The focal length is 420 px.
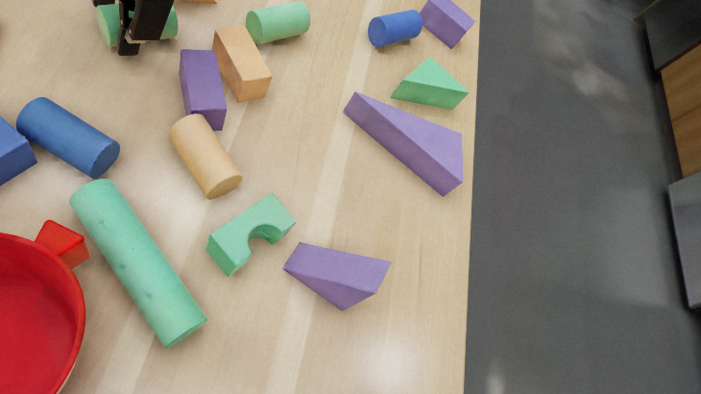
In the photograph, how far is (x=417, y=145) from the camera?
1.692 feet

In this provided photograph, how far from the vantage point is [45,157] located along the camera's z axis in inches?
14.48

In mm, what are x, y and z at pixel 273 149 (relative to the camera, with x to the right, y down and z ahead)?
(-88, -53, 475)

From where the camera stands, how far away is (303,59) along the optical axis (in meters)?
0.558

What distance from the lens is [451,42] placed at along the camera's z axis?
0.691 m

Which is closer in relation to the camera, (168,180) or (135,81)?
(168,180)

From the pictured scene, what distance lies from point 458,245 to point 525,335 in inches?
59.57

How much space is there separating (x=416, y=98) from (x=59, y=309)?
485mm

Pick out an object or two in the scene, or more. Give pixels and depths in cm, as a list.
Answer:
- purple block [195,89]: 42.1 cm
- orange block [235,49]: 46.8 cm
- blue cylinder [401,22]: 61.3 cm
- green arch block [278,223]: 39.5 cm
- long green cylinder [166,288]: 32.7 cm
- purple triangle [417,140]: 51.7 cm

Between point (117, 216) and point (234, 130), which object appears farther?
point (234, 130)

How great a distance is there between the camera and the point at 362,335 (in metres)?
0.418

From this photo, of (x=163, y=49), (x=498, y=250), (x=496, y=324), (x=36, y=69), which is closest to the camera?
(x=36, y=69)

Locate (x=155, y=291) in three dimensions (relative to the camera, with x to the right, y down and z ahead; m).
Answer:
(-0.157, 0.076, 0.323)

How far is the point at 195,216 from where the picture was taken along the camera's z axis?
40.2 centimetres

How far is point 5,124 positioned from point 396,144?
39.6 cm

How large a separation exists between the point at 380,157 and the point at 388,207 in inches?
2.73

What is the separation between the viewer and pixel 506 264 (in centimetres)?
193.6

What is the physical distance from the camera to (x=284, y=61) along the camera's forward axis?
54.2cm
